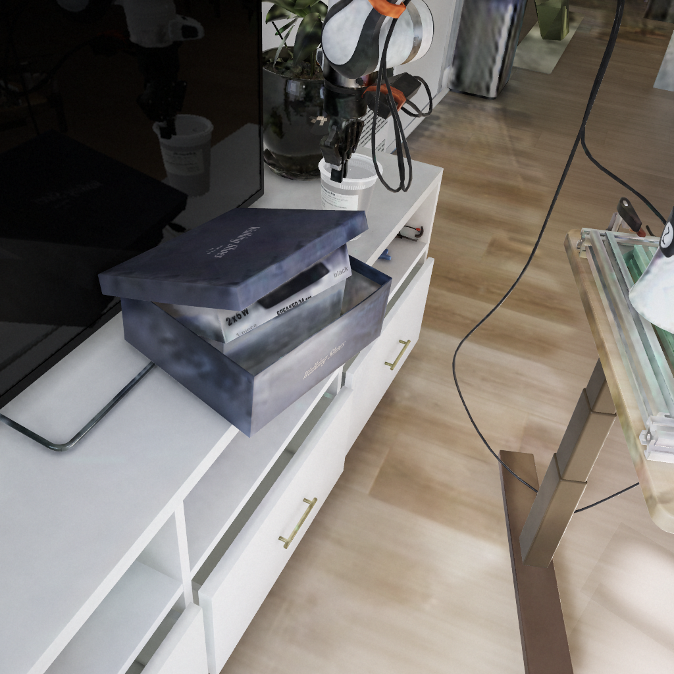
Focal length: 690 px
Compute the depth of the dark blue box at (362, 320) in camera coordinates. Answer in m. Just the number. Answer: 1.04
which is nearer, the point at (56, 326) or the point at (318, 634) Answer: point at (56, 326)
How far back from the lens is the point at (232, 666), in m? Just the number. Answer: 1.30
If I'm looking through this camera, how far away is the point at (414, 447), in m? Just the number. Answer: 1.77
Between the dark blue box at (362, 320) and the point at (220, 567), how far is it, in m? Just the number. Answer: 0.43
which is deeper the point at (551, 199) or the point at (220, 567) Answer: point at (551, 199)
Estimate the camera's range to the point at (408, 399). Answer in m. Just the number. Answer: 1.90
